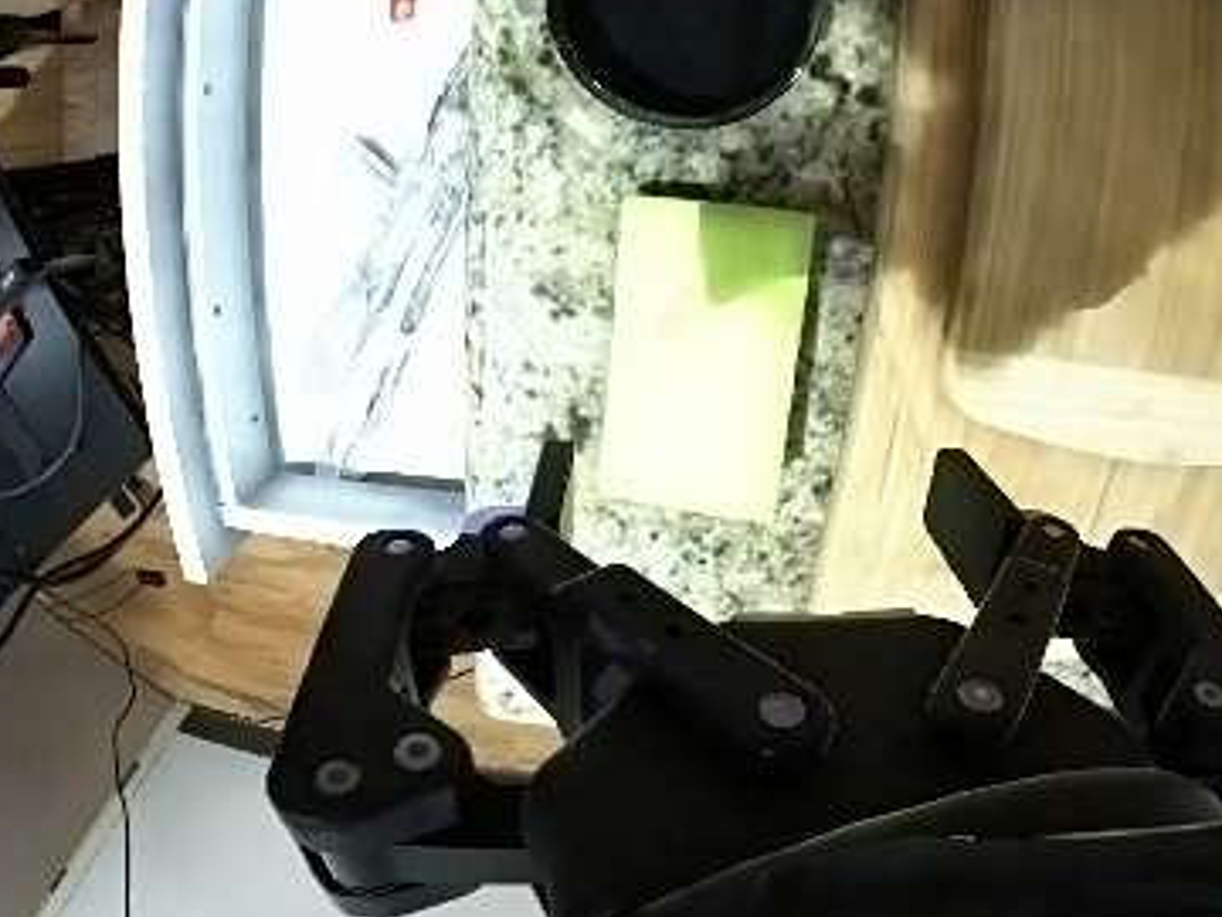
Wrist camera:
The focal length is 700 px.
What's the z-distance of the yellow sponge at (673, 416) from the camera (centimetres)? 25.2 centimetres
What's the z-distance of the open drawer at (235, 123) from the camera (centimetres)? 35.1 centimetres
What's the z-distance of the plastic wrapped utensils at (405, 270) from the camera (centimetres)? 37.4 centimetres
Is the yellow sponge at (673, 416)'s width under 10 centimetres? Yes
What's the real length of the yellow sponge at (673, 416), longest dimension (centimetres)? 11.4 centimetres
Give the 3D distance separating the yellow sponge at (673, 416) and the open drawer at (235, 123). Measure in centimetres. 31.4 centimetres
